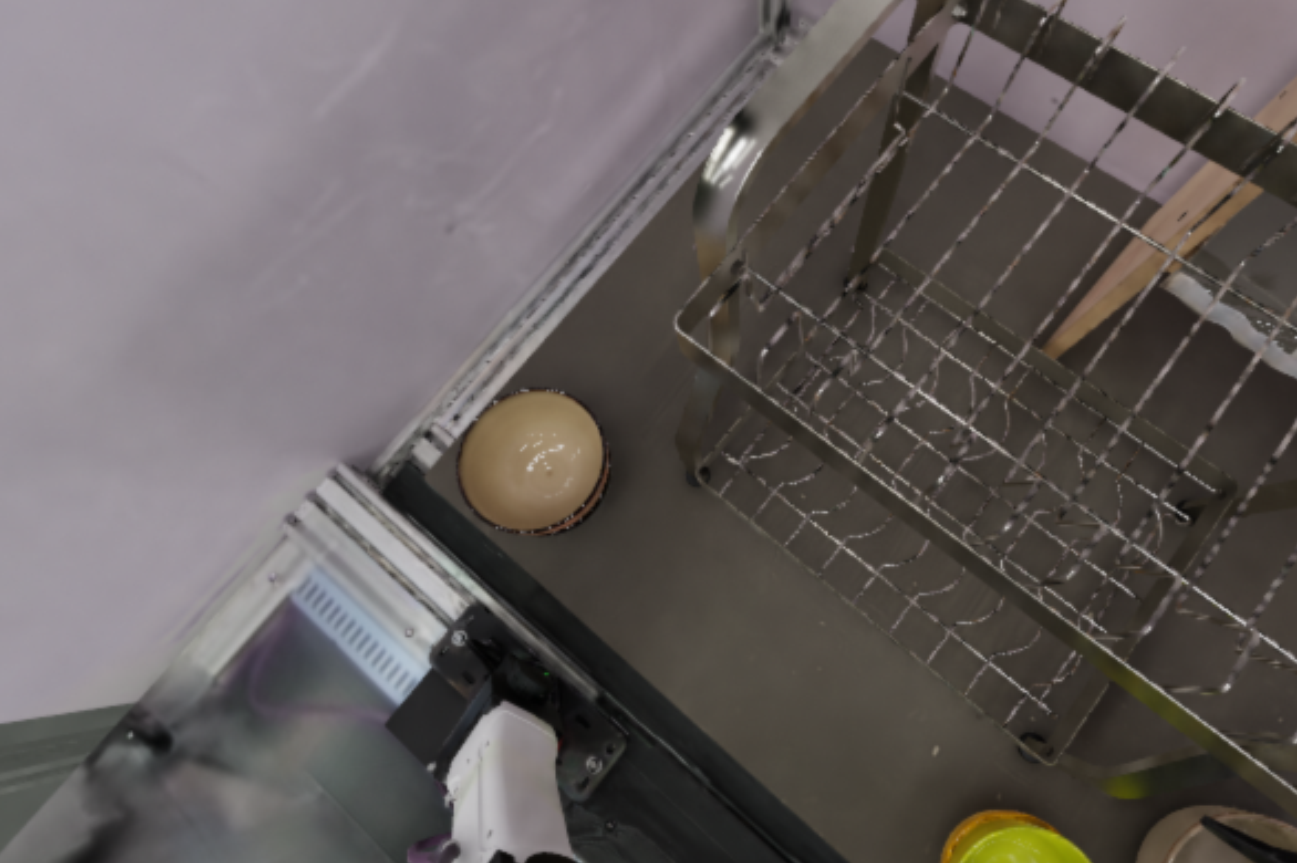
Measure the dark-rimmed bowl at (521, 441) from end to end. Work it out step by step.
Physical size ~ 13.5 cm
Opposite edges: (455, 461), (608, 461)
Apparent size = 608 - 455 = 153 px
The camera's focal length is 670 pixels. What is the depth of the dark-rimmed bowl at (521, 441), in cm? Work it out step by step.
Distance = focal length * physical size / apparent size = 670 * 13.5 / 153 = 59.1 cm
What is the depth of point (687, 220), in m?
0.742
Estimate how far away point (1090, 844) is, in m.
0.565
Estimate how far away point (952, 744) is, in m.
0.592
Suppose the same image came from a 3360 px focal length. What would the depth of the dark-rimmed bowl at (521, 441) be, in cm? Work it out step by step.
Distance = focal length * physical size / apparent size = 3360 * 13.5 / 153 = 296.5 cm
